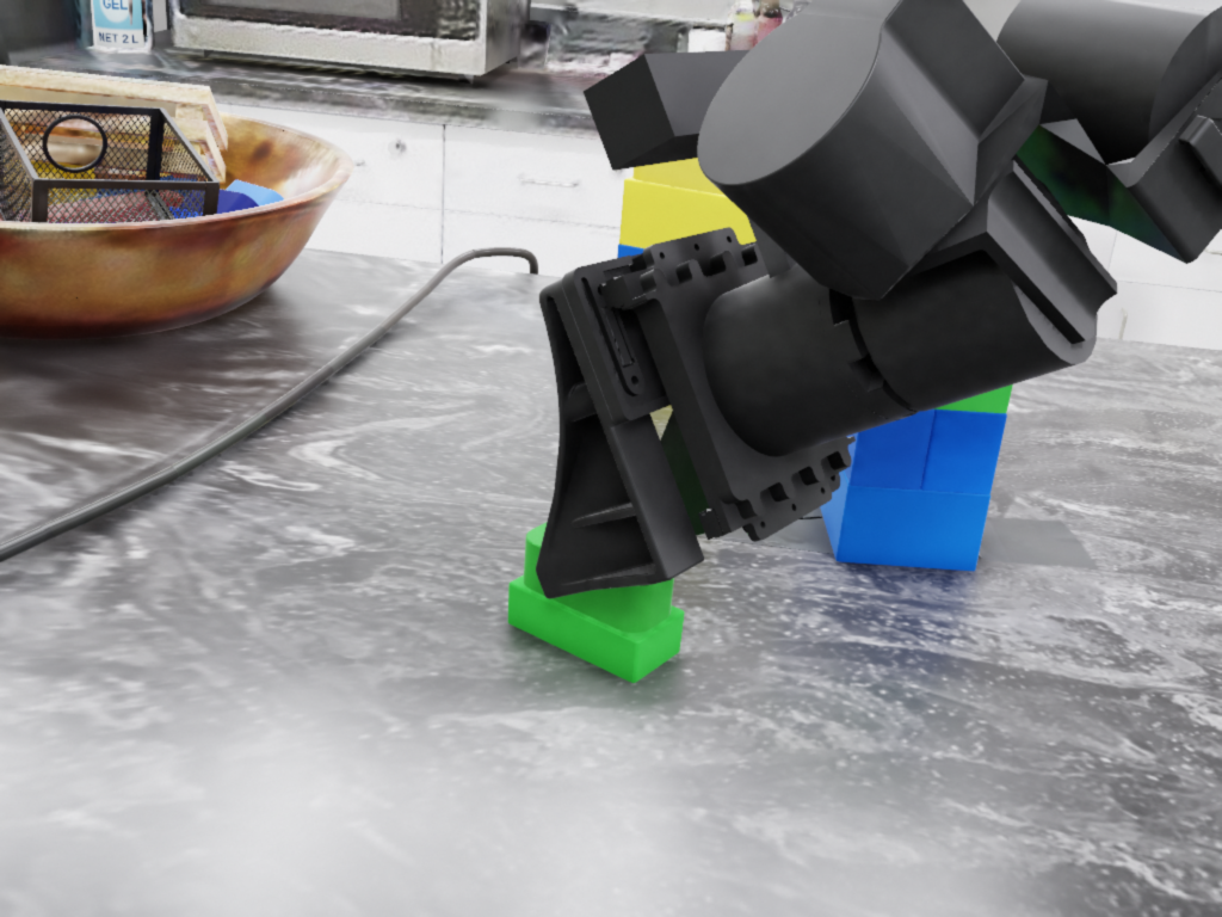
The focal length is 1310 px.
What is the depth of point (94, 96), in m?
0.878
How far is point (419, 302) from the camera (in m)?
0.867
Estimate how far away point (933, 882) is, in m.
0.401
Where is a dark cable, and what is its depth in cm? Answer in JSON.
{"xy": [165, 474], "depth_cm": 60.5}
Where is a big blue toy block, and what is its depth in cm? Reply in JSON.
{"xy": [878, 537], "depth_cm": 58.4}
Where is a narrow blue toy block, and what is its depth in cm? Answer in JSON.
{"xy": [976, 453], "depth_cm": 56.7}
